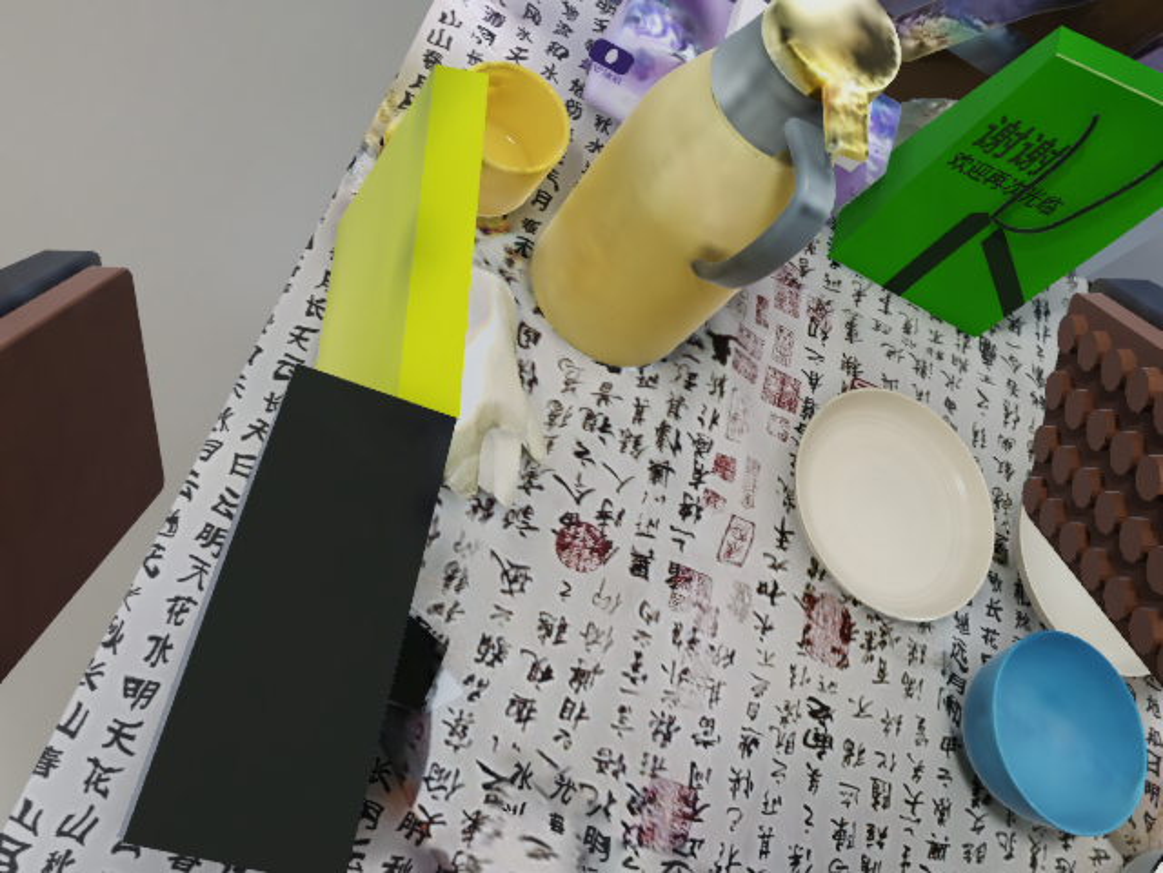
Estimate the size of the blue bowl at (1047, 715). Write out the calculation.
True size ≈ 14.8 cm
Edge pixels: (1009, 645), (1103, 834)
Apparent size = √((1103 - 1009)² + (834 - 645)²) = 211 px
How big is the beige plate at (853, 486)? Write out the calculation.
True size ≈ 19.6 cm
Edge pixels: (838, 394), (948, 615)
Apparent size = √((948 - 838)² + (615 - 394)²) = 247 px
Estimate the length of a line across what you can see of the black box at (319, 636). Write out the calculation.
True size ≈ 20.7 cm
Edge pixels: (236, 867), (406, 400)
Apparent size = √((406 - 236)² + (867 - 400)²) = 497 px
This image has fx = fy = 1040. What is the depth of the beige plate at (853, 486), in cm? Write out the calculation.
Depth = focal length · true size / apparent size = 1040 · 19.6 / 247 = 82.5 cm
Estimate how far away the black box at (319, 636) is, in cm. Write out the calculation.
Depth = focal length · true size / apparent size = 1040 · 20.7 / 497 = 43.3 cm
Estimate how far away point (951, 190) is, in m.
0.838
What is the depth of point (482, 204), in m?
0.776
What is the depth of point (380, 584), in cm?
45.3
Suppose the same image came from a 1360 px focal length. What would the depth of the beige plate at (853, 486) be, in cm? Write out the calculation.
Depth = focal length · true size / apparent size = 1360 · 19.6 / 247 = 107.9 cm
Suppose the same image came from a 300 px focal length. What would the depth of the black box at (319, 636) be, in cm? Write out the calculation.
Depth = focal length · true size / apparent size = 300 · 20.7 / 497 = 12.5 cm
